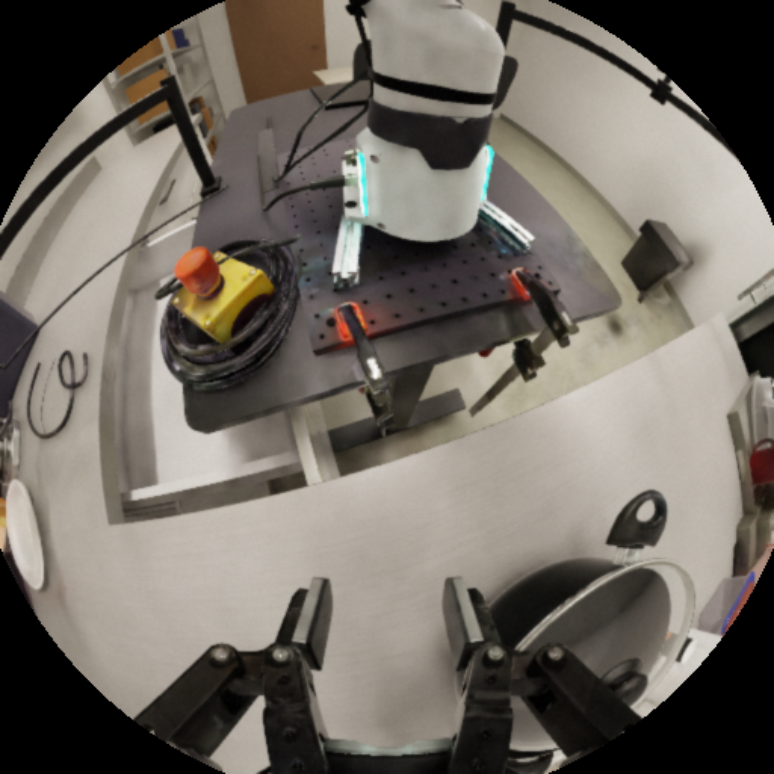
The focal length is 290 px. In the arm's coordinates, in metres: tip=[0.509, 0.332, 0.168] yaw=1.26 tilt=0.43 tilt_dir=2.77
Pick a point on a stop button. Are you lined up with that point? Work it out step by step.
Stop button: pixel (239, 283)
Where the gripper would land: (382, 527)
Error right in the image ≈ -0.133 m
Error up in the image ≈ 0.212 m
Image right, in the arm's axes = (cos(yaw), sin(yaw)) = (cos(1.26), sin(1.26)) = (0.306, 0.952)
Image up, in the arm's axes = (-sin(yaw), cos(yaw)) = (-0.952, 0.306)
Move = error right × image right + error up × image up = -0.133 × (0.306, 0.952) + 0.212 × (-0.952, 0.306) = (-0.243, -0.062) m
New position = tip + move = (0.509, 0.332) + (-0.243, -0.062) = (0.266, 0.270) m
Length of the move = √((-0.243)² + (-0.062)²) = 0.251 m
Lined up (within 0.02 m)? 0.251 ≥ 0.02, so no
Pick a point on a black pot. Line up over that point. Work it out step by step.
Black pot: pixel (523, 609)
Where the gripper would land: (382, 527)
Error right in the image ≈ 0.118 m
Error up in the image ≈ -0.074 m
Image right, in the arm's axes = (cos(yaw), sin(yaw)) = (cos(1.26), sin(1.26)) = (0.306, 0.952)
Image up, in the arm's axes = (-sin(yaw), cos(yaw)) = (-0.952, 0.306)
Move = error right × image right + error up × image up = 0.118 × (0.306, 0.952) + (-0.074) × (-0.952, 0.306) = (0.107, 0.090) m
New position = tip + move = (0.509, 0.332) + (0.107, 0.090) = (0.616, 0.422) m
Length of the move = √(0.107² + 0.090²) = 0.140 m
Lined up already (within 0.02 m)? 0.140 ≥ 0.02, so no
